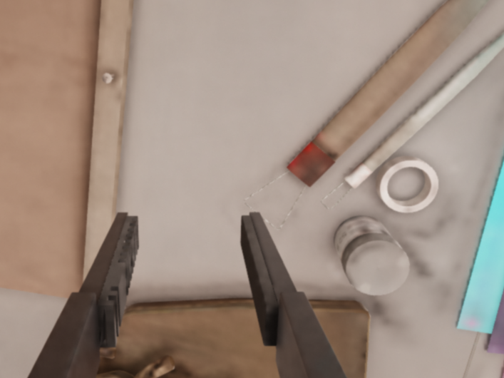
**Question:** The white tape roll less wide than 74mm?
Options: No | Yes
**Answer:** Yes

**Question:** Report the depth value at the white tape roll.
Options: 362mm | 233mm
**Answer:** 362mm

